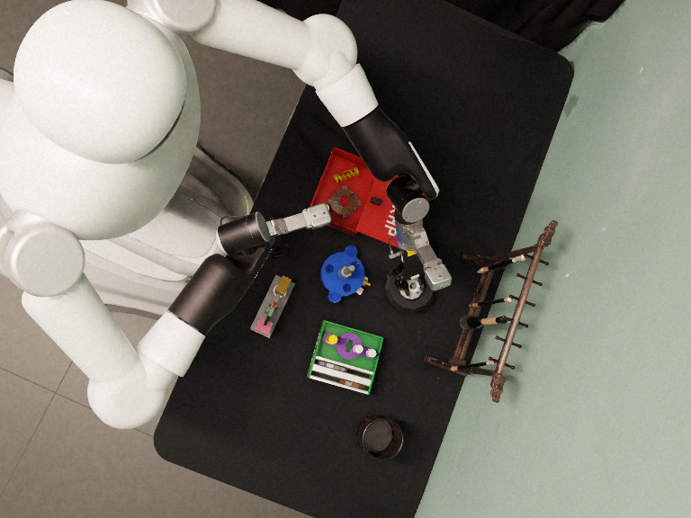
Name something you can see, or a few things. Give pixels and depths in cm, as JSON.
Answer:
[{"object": "black mesh pen holder", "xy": [383, 430], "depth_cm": 154.9}, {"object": "purple plate", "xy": [340, 343], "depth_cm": 154.0}, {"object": "brown ring disc", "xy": [342, 212], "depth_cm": 157.6}, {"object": "large thick brush", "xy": [471, 324], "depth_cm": 145.5}, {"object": "dark brown brush rack", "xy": [497, 258], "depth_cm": 149.4}, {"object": "grey stand", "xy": [262, 327], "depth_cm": 143.8}]

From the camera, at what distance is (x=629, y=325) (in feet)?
3.274

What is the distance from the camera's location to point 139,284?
211.8 centimetres

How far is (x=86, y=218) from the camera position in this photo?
101.8 centimetres

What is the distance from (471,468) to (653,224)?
59.1cm

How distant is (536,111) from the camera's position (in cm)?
170.2

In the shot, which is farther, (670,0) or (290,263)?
(290,263)

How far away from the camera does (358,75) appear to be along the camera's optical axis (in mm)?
1255

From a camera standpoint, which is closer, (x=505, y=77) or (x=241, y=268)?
(x=241, y=268)

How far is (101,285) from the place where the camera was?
2.117 meters

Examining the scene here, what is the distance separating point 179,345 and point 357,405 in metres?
0.515

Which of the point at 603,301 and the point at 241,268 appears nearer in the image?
the point at 603,301

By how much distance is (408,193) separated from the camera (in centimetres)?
134.4

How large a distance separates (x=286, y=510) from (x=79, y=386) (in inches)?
30.04

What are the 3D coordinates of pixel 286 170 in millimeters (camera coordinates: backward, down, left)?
(-1592, -204, 135)

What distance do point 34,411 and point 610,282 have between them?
178.2cm

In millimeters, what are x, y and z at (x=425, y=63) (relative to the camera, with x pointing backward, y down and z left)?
(-1673, -473, -192)

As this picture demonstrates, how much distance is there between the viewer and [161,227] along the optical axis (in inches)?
77.74
